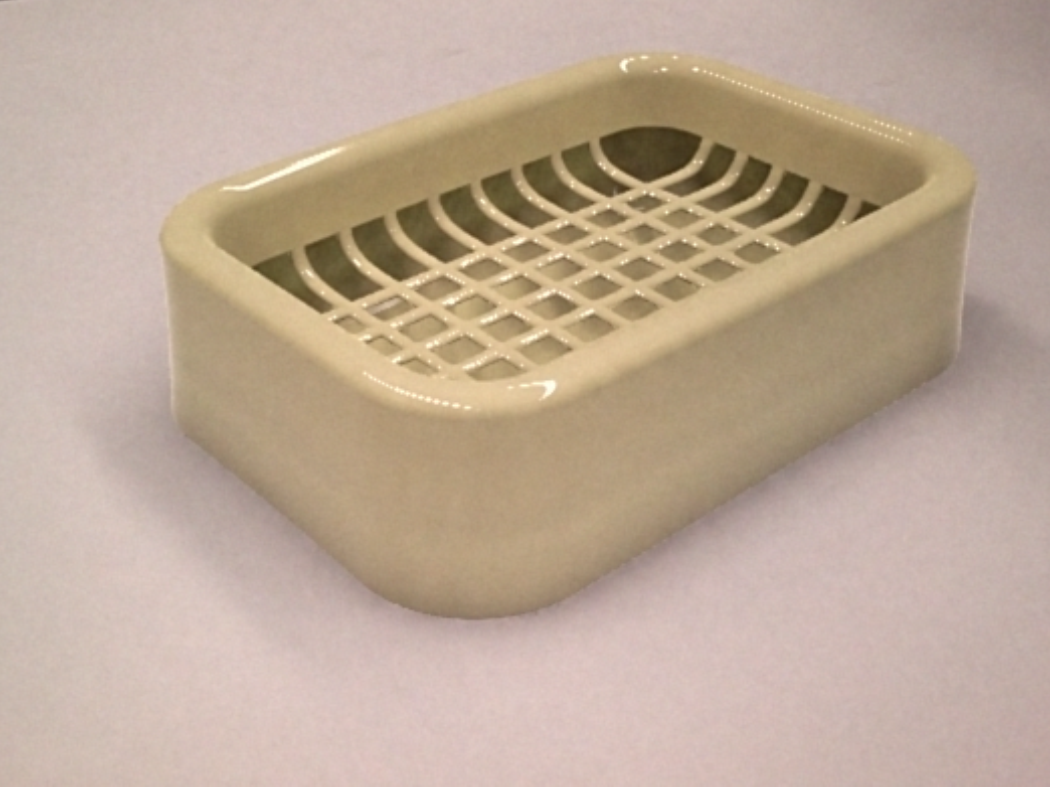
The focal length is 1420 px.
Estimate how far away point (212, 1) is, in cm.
41.8
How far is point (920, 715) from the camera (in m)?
0.176
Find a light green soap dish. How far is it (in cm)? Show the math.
Position in the image: (821, 325)
Edge pixels: (206, 452), (975, 196)
Size in pixels = √((975 - 206)² + (452 - 196)²) = 810 px
Actual size ≈ 12.7 cm
Depth = focal length × actual size / size in pixels = 1420 × 12.7 / 810 = 22.3 cm
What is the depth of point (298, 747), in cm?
17.2
